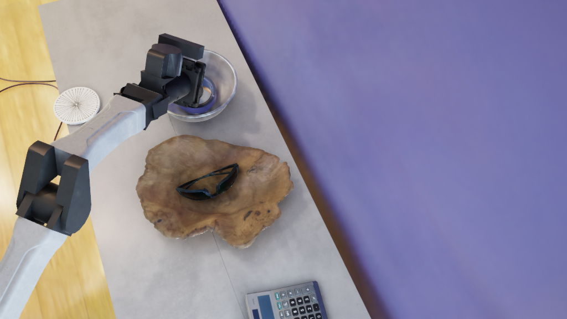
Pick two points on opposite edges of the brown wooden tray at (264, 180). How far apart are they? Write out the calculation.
Actual size ≈ 28.9 cm
Edges: (138, 179), (277, 203)
Size in the image = √((277 − 138)² + (203 − 179)²) = 141 px
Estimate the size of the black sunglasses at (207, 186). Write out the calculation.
Actual size ≈ 12.1 cm
Edges: (183, 196), (238, 174)
Size in the image = √((238 − 183)² + (196 − 174)²) = 59 px
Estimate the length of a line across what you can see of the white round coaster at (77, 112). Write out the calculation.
Actual size ≈ 10.4 cm
Edges: (54, 113), (98, 98)
Size in the image = √((98 − 54)² + (113 − 98)²) = 46 px
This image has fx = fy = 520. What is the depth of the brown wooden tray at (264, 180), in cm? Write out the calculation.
Distance from the camera = focal length × actual size ÷ size in the image = 520 × 28.9 ÷ 141 = 106.6 cm
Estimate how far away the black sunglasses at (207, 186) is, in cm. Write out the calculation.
Distance from the camera = focal length × actual size ÷ size in the image = 520 × 12.1 ÷ 59 = 106.6 cm
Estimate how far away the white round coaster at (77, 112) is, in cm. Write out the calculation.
Distance from the camera = focal length × actual size ÷ size in the image = 520 × 10.4 ÷ 46 = 117.6 cm
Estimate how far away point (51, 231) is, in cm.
78.9
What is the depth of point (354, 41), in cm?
74.1
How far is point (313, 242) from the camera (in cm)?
106.9
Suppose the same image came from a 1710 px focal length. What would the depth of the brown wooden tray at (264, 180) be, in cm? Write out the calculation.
Distance from the camera = focal length × actual size ÷ size in the image = 1710 × 28.9 ÷ 141 = 350.5 cm
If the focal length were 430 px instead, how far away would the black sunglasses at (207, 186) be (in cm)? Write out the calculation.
Distance from the camera = focal length × actual size ÷ size in the image = 430 × 12.1 ÷ 59 = 88.2 cm
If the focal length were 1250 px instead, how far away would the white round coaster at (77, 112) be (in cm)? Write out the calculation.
Distance from the camera = focal length × actual size ÷ size in the image = 1250 × 10.4 ÷ 46 = 282.6 cm
